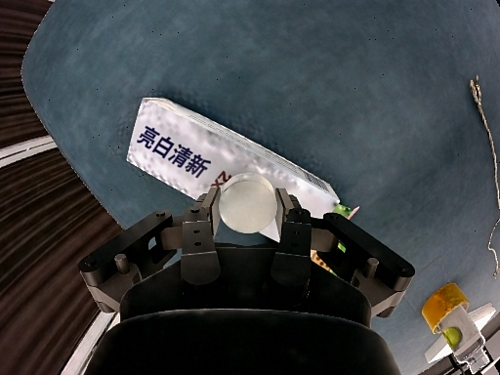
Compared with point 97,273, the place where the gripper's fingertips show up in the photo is higher.
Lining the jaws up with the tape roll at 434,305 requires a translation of 13 inches to the right and 9 inches down.
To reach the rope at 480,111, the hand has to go right.
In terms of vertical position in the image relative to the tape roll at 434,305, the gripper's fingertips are further up.
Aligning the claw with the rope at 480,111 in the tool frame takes 12 inches to the right and 4 inches up.
